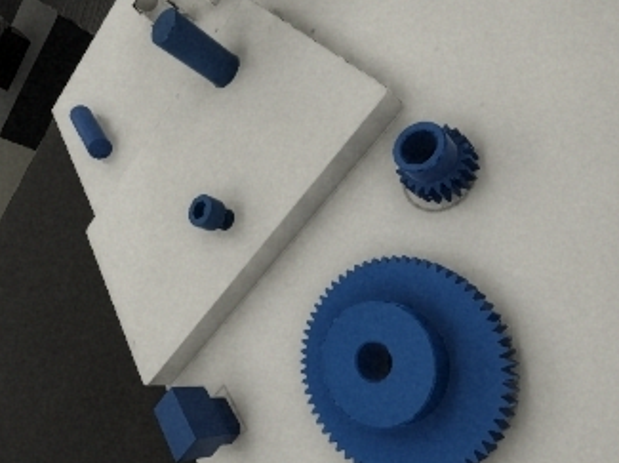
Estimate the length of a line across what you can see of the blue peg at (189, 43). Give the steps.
True size ≈ 3.9 cm
Edge pixels: (156, 20), (235, 75)
Size in the image = √((235 - 156)² + (75 - 20)²) = 96 px
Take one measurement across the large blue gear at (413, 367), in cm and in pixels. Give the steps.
True size ≈ 6.0 cm
Edge pixels: (312, 408), (502, 332)
Size in the image = √((502 - 312)² + (408 - 332)²) = 205 px
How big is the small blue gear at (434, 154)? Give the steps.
True size ≈ 2.2 cm
Edge pixels: (429, 122), (442, 198)
Size in the image = √((442 - 429)² + (198 - 122)²) = 77 px
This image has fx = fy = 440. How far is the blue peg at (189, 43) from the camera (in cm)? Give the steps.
Depth = focal length · true size / size in the image = 440 · 3.9 / 96 = 17.9 cm
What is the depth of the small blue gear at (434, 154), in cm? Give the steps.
Depth = focal length · true size / size in the image = 440 · 2.2 / 77 = 12.6 cm
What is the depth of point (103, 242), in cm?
23.5
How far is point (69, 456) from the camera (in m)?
0.241
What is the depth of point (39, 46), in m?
0.451
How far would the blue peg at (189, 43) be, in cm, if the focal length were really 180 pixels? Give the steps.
Depth = focal length · true size / size in the image = 180 · 3.9 / 96 = 7.3 cm
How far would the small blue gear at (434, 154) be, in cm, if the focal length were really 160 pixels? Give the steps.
Depth = focal length · true size / size in the image = 160 · 2.2 / 77 = 4.6 cm
